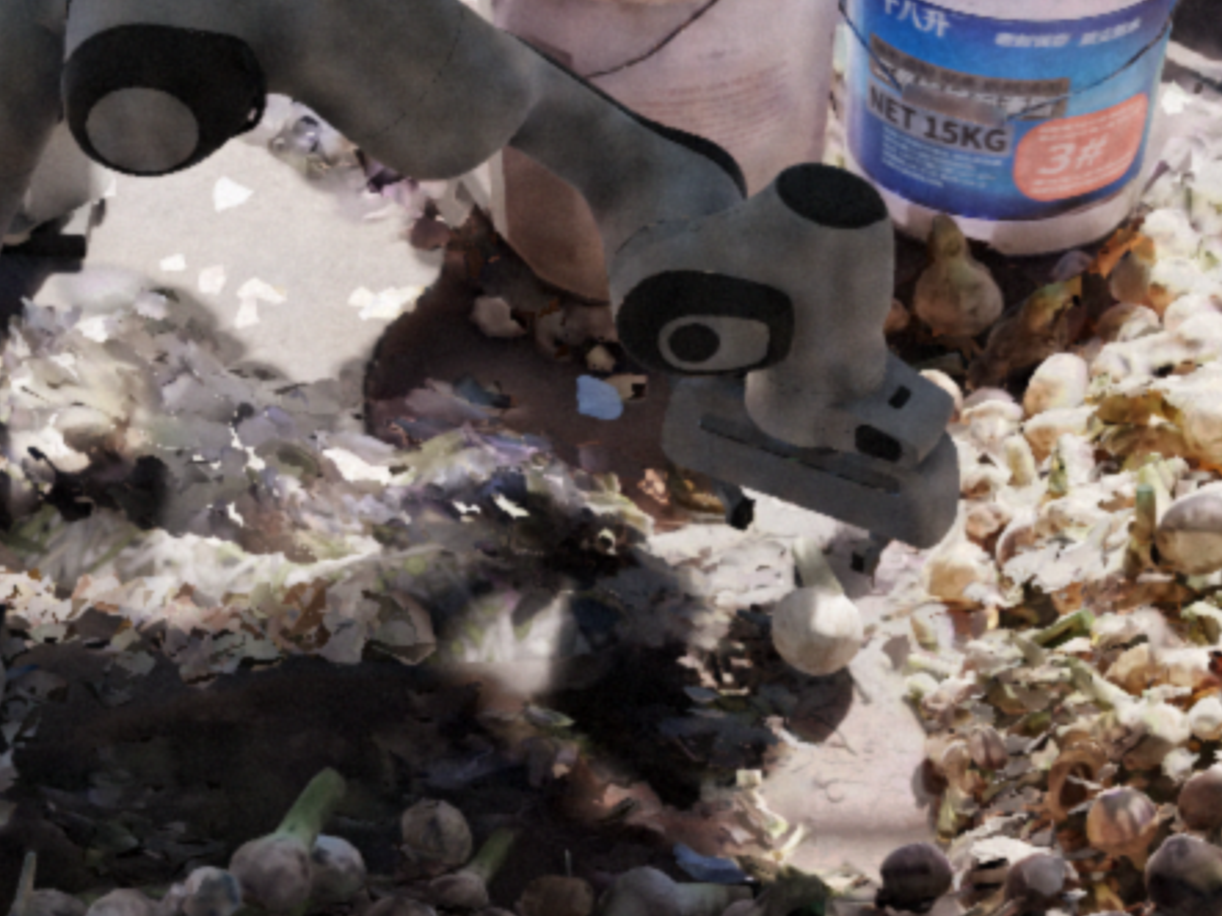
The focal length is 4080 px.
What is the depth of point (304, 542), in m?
2.997
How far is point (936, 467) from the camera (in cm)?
263.3
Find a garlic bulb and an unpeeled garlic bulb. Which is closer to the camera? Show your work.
Garlic bulb: at (950, 307), depth ≈ 318.2 cm
Unpeeled garlic bulb: at (1190, 544), depth ≈ 276.9 cm
Compare the depths: 276.9 < 318.2
Closer: unpeeled garlic bulb
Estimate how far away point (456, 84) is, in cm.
246.1
